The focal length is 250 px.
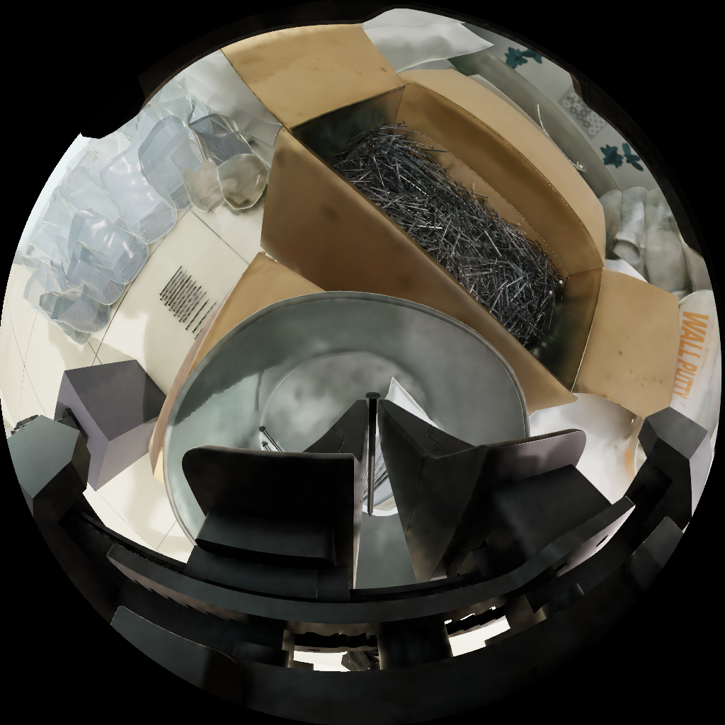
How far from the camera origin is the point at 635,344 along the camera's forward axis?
0.607ft

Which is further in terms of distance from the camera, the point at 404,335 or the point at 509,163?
the point at 509,163

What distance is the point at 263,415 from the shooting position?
21.5cm

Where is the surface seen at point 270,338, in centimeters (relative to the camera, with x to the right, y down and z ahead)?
(-5.8, -1.5, 15.0)

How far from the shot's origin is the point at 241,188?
1.063 ft

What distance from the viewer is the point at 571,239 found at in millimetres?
289

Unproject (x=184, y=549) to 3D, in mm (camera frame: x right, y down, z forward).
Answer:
(-479, 504, 418)

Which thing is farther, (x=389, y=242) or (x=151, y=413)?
(x=151, y=413)

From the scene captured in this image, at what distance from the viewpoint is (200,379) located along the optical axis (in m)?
0.118

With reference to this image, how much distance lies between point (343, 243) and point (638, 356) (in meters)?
0.386

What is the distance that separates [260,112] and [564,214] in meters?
0.512

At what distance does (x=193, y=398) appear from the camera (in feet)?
0.399

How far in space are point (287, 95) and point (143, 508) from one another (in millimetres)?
851

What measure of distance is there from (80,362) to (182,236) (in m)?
0.429

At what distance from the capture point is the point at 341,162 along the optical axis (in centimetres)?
24.4

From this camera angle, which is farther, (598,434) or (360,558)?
(598,434)

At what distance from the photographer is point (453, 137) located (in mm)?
272
